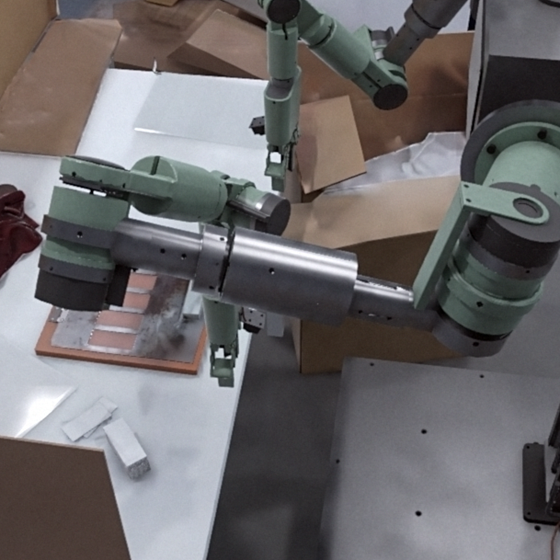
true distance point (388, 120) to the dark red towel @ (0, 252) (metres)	1.00
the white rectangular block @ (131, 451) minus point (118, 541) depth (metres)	0.26
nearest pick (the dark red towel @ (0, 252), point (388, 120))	dark red towel @ (0, 252)
